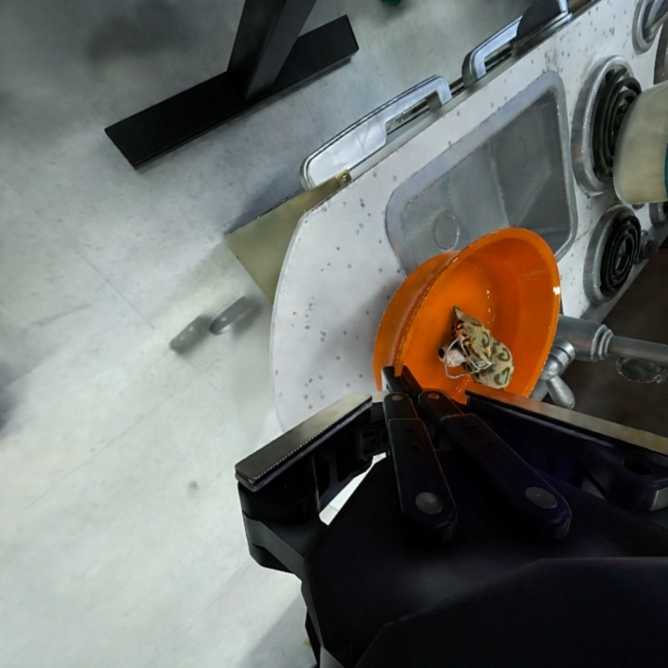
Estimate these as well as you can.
Estimate the real-world distance between the tap spout near [630, 350] and point [187, 561]. Answer: 108.6 centimetres
Using depth, how far is point [638, 312] from point [290, 36]? Answer: 70.3 centimetres
Give me the depth of the tap spout near [630, 350]. Answer: 25.6 centimetres
Estimate the distance from the camera to point [290, 36]. Answer: 45.9 centimetres
delta depth point [187, 561] vs point [444, 303]? Answer: 59.9 centimetres
How much further from the lens than point [458, 297] is point [468, 194]? Answer: 12.2 centimetres
how about point [266, 85], is it farther than 130 centimetres from the camera Answer: no
